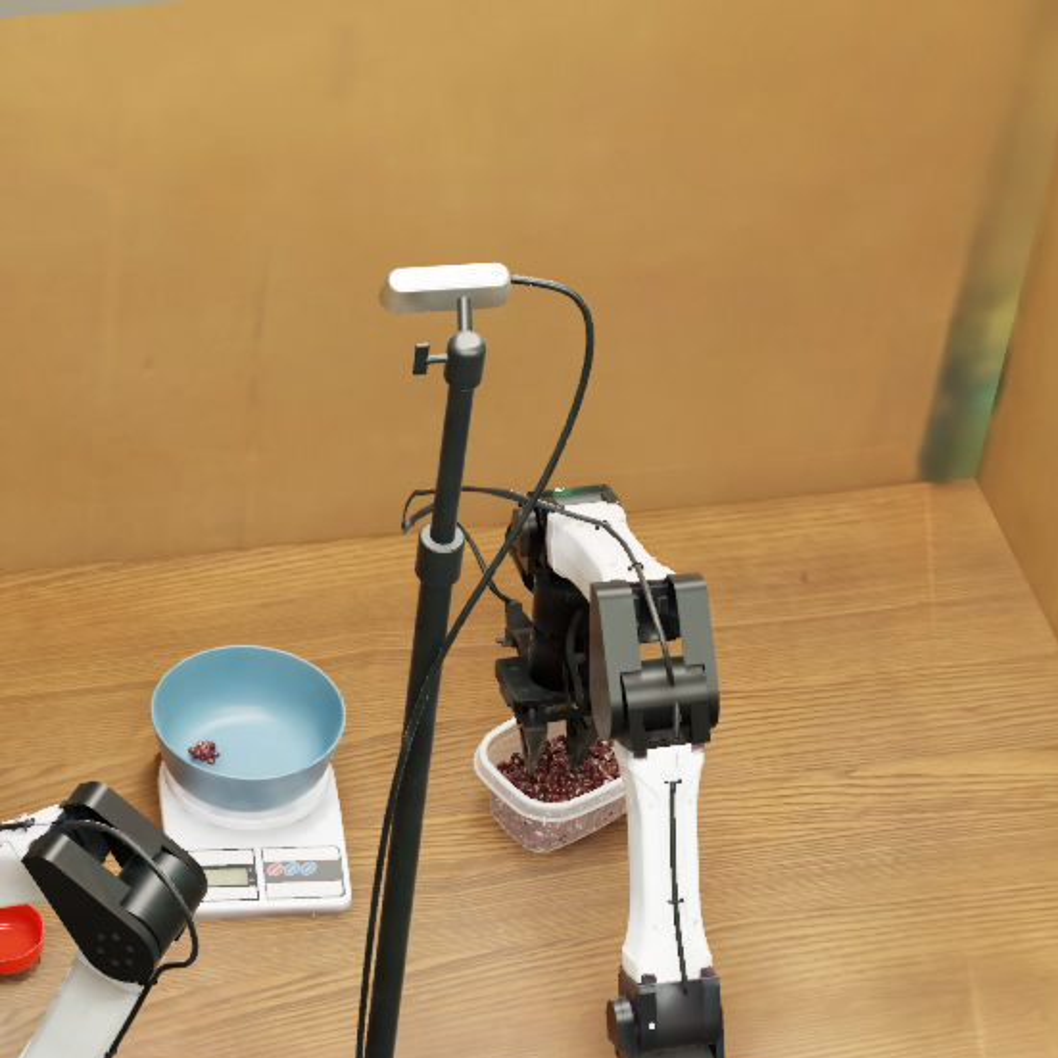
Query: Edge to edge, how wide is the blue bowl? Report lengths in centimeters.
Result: 16 centimeters
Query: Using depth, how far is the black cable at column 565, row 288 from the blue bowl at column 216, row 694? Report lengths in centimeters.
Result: 98 centimeters
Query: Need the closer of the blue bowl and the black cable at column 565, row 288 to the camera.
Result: The black cable
